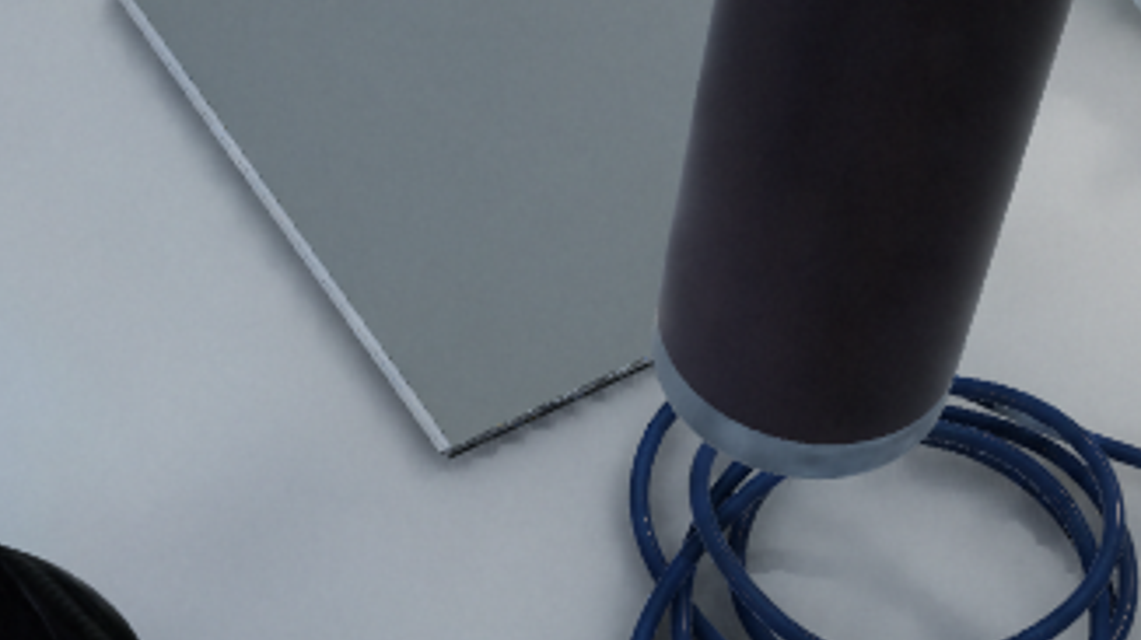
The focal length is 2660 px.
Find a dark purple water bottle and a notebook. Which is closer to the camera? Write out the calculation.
Dark purple water bottle: pixel (834, 96), depth ≈ 62.3 cm
Notebook: pixel (376, 110), depth ≈ 98.5 cm
Comparison: 62.3 < 98.5
Answer: dark purple water bottle
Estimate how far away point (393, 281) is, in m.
0.924
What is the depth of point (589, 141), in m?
0.979
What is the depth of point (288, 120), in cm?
97.9
